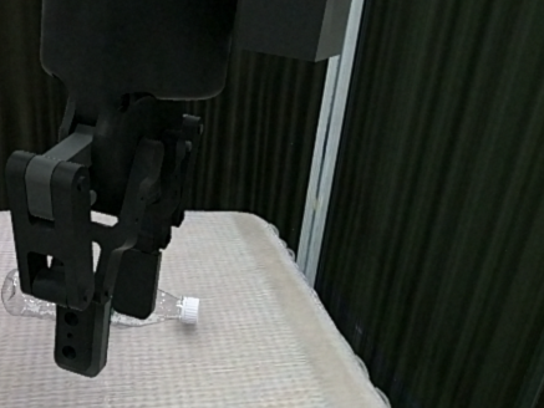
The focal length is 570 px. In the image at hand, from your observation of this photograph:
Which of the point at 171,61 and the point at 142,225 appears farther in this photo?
the point at 142,225

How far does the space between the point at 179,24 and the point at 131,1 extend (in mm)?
18

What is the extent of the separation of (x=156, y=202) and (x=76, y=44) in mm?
92

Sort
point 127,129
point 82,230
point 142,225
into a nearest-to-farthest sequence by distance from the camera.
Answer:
point 82,230
point 127,129
point 142,225

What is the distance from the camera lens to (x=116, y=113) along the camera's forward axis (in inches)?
7.93

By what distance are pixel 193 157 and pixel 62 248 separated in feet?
0.398

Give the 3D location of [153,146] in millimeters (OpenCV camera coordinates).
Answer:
(-47, -23, 221)

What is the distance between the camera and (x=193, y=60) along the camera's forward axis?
8.09 inches

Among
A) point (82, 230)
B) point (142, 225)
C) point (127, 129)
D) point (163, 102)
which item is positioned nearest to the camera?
point (82, 230)

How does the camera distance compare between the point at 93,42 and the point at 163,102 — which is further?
the point at 163,102

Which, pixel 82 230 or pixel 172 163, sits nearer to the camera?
pixel 82 230

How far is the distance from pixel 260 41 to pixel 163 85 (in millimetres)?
45

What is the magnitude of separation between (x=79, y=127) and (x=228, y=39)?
6.7 centimetres

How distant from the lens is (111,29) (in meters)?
0.191

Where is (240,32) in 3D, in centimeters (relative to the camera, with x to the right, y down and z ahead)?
(-1.0, -5.3, 17.6)

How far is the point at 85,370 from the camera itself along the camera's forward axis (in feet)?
0.767

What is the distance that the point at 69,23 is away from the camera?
0.639 ft

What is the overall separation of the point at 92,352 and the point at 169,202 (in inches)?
2.96

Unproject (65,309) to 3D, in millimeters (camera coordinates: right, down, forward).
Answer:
(-84, 43, 225)

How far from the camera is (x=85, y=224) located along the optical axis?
19.2cm

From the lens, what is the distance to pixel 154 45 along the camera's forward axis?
7.70 inches

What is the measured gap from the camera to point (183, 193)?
0.975ft

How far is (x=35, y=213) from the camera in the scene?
185 millimetres
